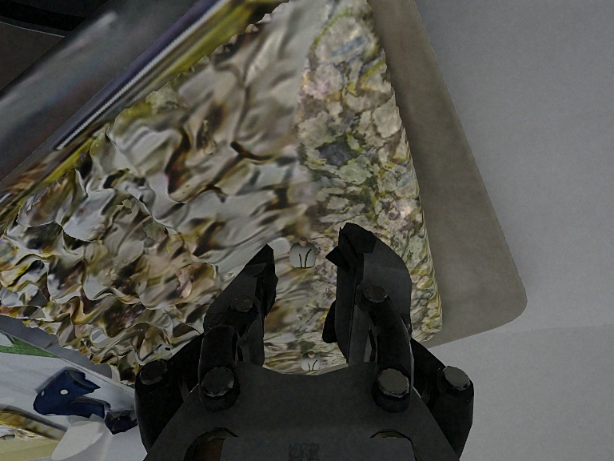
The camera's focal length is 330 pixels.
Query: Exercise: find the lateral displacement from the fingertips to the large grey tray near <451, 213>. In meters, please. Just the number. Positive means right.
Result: 0.080
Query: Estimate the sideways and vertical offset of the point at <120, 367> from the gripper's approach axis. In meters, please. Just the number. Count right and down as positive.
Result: (-0.141, 0.120)
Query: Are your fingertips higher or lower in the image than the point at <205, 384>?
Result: higher
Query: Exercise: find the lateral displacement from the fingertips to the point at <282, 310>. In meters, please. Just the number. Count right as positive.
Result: -0.014
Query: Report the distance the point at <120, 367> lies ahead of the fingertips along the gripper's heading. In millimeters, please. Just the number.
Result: 28
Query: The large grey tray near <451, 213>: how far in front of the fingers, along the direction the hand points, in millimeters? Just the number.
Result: 22
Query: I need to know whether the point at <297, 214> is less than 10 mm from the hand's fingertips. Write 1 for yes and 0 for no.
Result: 0
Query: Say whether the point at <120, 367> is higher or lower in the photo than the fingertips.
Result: lower
